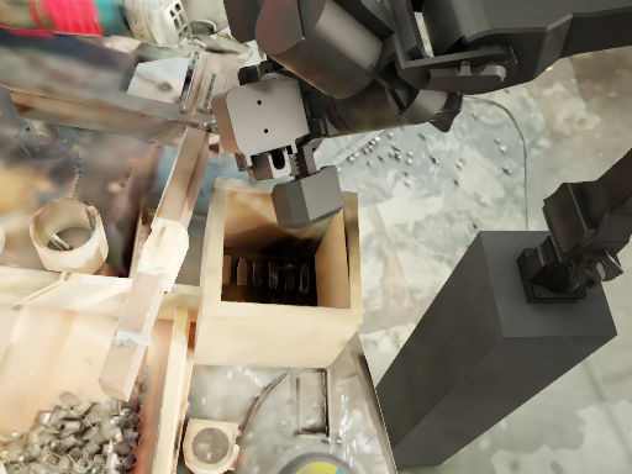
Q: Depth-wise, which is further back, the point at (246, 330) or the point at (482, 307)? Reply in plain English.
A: I'd go with the point at (482, 307).
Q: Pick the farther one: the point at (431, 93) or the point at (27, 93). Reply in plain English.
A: The point at (27, 93) is more distant.
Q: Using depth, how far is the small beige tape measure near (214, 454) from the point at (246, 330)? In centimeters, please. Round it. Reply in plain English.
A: About 12 centimeters, straight-line.
